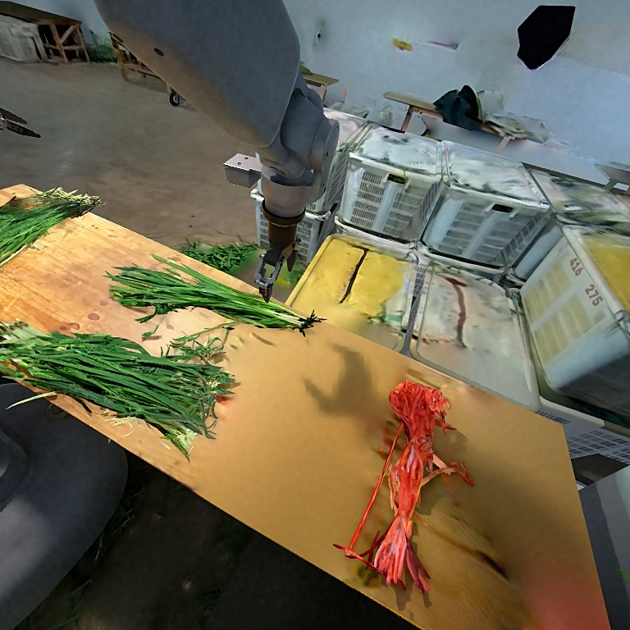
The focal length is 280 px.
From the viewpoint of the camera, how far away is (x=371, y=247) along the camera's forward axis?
1.443 metres

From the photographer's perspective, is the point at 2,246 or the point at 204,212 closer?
the point at 2,246

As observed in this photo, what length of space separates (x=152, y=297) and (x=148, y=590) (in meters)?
0.811

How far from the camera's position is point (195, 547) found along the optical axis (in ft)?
2.776

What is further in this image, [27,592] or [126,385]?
[27,592]

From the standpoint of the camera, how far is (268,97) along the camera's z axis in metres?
0.246

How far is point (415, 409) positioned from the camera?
54.4 centimetres

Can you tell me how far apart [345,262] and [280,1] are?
1.110 meters

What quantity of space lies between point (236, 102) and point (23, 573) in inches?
39.07

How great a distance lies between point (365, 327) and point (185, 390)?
706mm

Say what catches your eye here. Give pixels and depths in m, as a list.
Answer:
- thin red strand [371, 502]: 0.478 m

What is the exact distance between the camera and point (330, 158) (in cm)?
36.2

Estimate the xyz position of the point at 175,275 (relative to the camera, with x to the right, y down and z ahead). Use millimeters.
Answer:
(-375, -107, 752)

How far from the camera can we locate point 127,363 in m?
0.542

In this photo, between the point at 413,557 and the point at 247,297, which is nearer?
the point at 413,557

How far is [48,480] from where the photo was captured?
69.0cm

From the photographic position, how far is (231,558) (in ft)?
2.765

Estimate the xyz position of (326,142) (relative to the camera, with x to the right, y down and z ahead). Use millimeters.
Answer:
(13, -203, 330)
